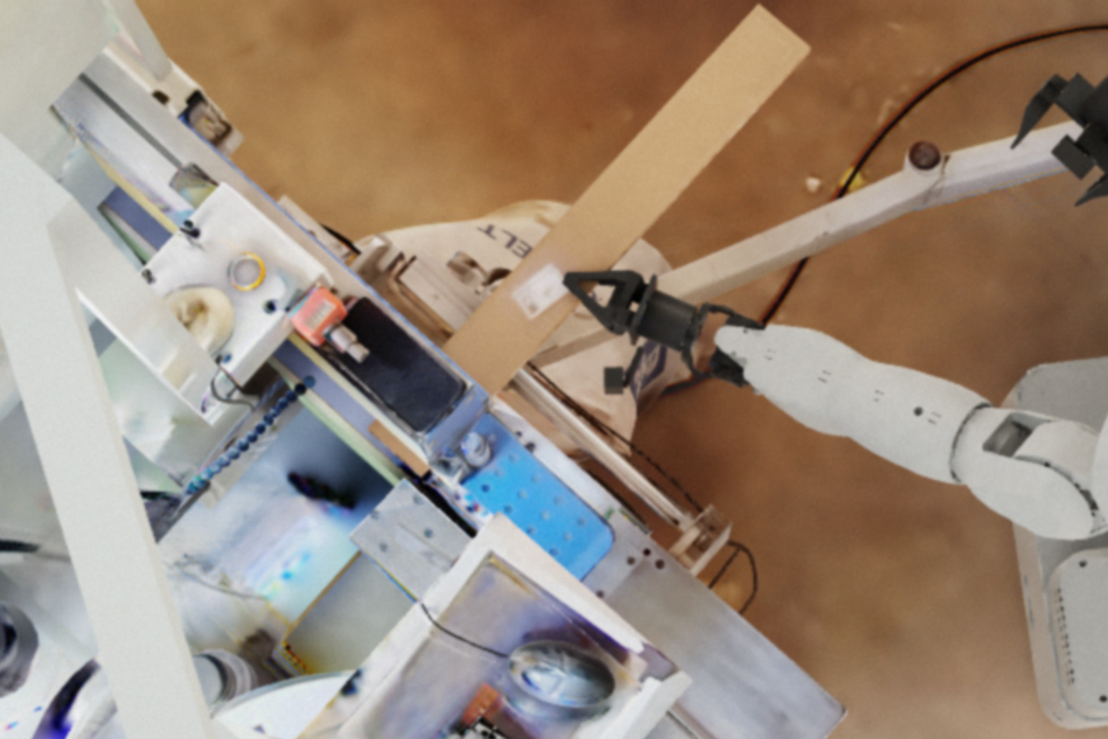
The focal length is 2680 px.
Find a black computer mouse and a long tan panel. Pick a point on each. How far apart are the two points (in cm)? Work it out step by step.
Black computer mouse: pixel (569, 683), depth ~ 268.0 cm
Long tan panel: pixel (770, 56), depth ~ 312.7 cm
Gap across the image ~ 72.0 cm
Depth gap = 312.7 - 268.0 = 44.7 cm
Total distance = sqrt(gap across the image**2 + depth gap**2) = sqrt(72.0**2 + 44.7**2) = 84.7 cm
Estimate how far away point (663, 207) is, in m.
3.094
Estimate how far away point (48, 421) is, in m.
1.994
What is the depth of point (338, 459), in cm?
333.1
